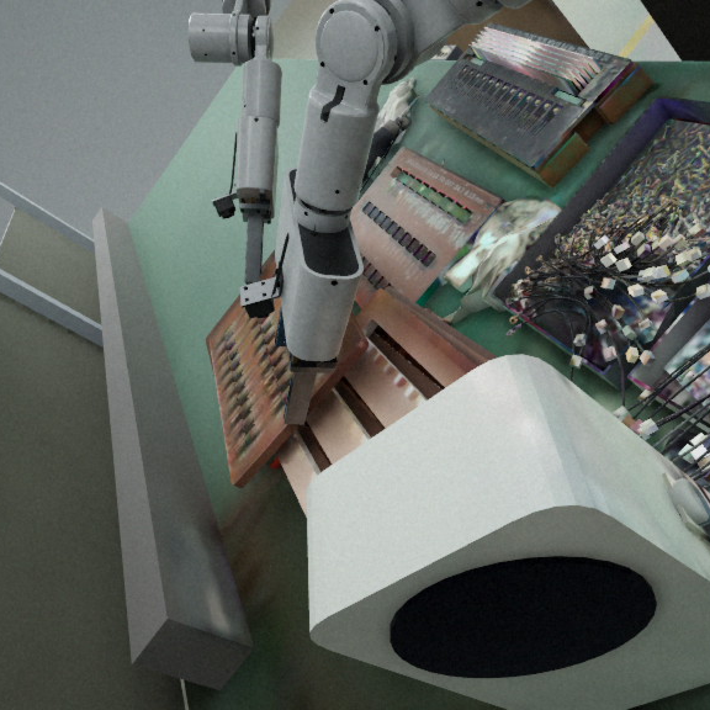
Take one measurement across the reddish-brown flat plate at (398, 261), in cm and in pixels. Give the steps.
Physical size ≈ 15.4 cm
Edges: (378, 271), (456, 172)
Size in pixels = √((456 - 378)² + (271 - 172)²) = 126 px
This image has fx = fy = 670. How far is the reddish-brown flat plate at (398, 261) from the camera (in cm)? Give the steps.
Distance from the camera = focal length · physical size / size in pixels = 670 · 15.4 / 126 = 81.9 cm
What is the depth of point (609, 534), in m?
0.25
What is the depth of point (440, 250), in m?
0.77
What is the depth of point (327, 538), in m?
0.31
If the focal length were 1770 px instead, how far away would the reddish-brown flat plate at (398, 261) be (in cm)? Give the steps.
Distance from the camera = focal length · physical size / size in pixels = 1770 · 15.4 / 126 = 216.3 cm
